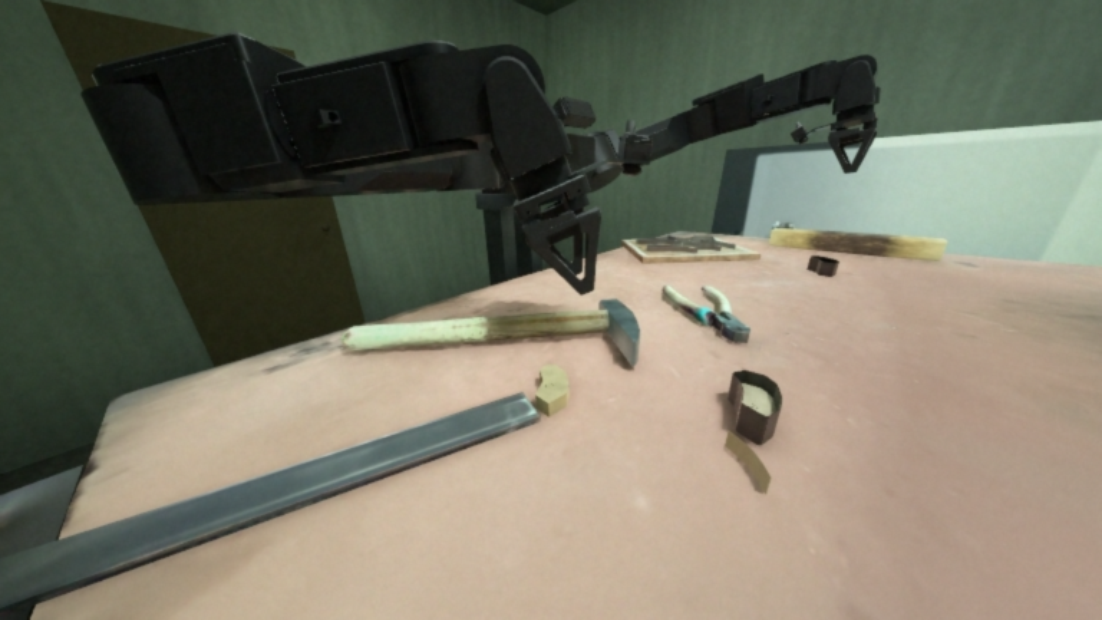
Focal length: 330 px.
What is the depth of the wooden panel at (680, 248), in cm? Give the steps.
True size ≈ 25.4 cm
Edge pixels: (627, 250), (743, 247)
Apparent size = √((743 - 627)² + (250 - 247)²) = 116 px
Distance from the camera = focal length × true size / apparent size = 330 × 25.4 / 116 = 72.3 cm
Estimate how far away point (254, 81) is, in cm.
25.4
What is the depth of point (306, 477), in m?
0.197
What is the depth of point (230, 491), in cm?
19.0
